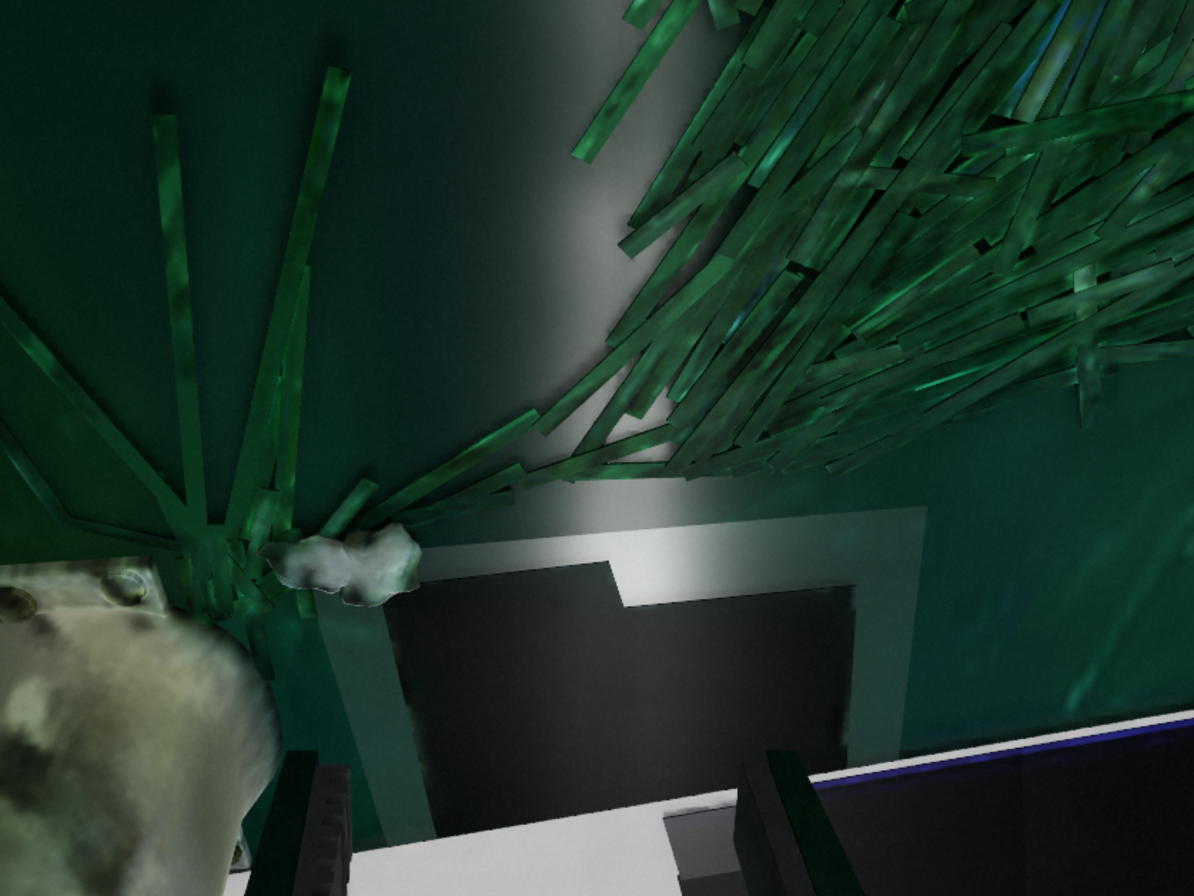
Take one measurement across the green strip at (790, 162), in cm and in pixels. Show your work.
Real span: about 4.4 cm
Endpoints: (725, 256), (891, 18)
Apparent span = sqrt((891 - 725)^2 + (256 - 18)^2) = 290 px
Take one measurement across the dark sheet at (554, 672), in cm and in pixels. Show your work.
Real span: about 12.2 cm
Endpoints: (345, 707), (915, 612)
Apparent span = sqrt((915 - 345)^2 + (707 - 612)^2) = 578 px
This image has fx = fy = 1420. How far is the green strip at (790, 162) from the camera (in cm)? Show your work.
Distance from the camera = focal length * real span / apparent span = 1420 * 4.4 / 290 = 21.5 cm
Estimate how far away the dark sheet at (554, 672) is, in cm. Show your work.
Distance from the camera = focal length * real span / apparent span = 1420 * 12.2 / 578 = 30.0 cm
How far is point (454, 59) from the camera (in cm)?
21.7
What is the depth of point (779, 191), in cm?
22.8
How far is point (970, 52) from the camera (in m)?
0.21
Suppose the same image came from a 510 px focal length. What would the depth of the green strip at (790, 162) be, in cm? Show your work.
Distance from the camera = focal length * real span / apparent span = 510 * 4.4 / 290 = 7.7 cm
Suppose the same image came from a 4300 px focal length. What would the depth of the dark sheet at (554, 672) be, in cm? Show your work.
Distance from the camera = focal length * real span / apparent span = 4300 * 12.2 / 578 = 90.8 cm
